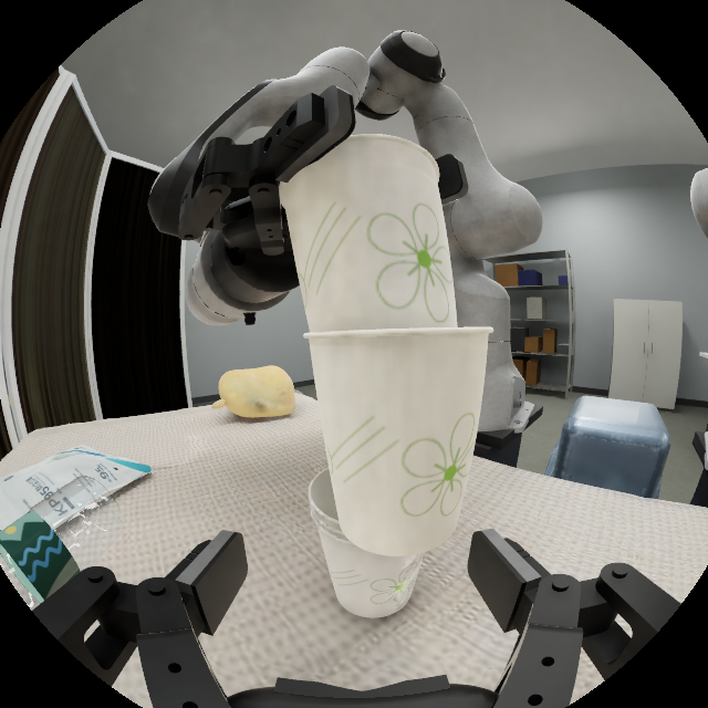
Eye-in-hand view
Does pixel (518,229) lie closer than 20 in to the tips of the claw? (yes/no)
Yes
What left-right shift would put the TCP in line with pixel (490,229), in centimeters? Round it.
That's 19 cm to the right.
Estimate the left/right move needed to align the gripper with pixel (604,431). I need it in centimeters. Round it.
Should be 39 cm to the right.
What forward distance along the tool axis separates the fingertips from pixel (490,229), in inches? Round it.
Still 9 in.
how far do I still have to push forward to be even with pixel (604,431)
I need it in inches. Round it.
About 9 in along the axis.
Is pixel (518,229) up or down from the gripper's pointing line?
It's up.
